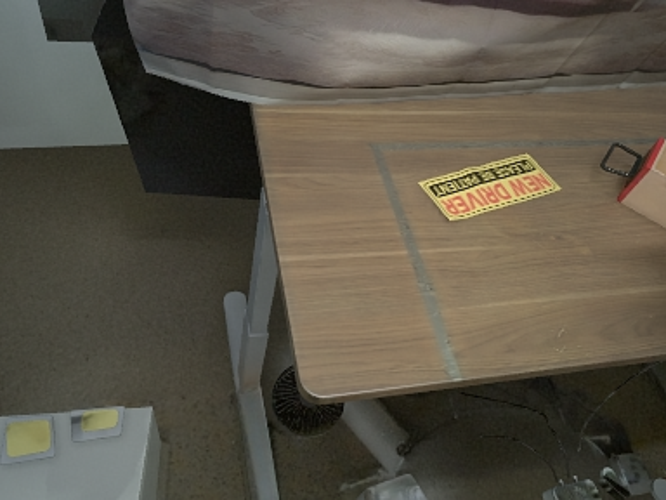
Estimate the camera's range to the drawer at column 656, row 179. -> 97 centimeters
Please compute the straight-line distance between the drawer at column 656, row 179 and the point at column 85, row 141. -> 186 centimeters
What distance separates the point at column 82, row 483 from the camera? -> 107 centimeters
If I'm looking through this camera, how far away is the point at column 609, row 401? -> 178 centimeters
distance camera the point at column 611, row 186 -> 106 centimeters
